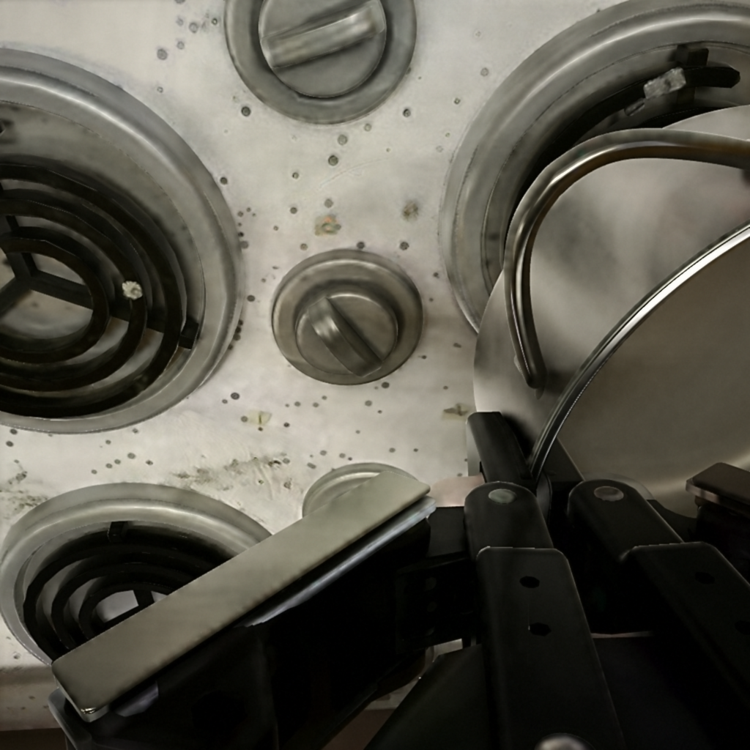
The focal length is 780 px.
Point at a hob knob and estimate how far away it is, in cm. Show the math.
Pixel: (345, 326)
Endpoints: (295, 325), (397, 334)
Size in the image = sqrt((397 - 295)^2 + (334 - 325)^2) = 102 px
Physical size ≈ 3.5 cm
Distance from the camera = focal length * physical size / size in the image = 780 * 3.5 / 102 = 26.8 cm
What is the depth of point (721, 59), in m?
0.220
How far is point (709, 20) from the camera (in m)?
0.209
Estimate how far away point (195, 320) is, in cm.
26.5
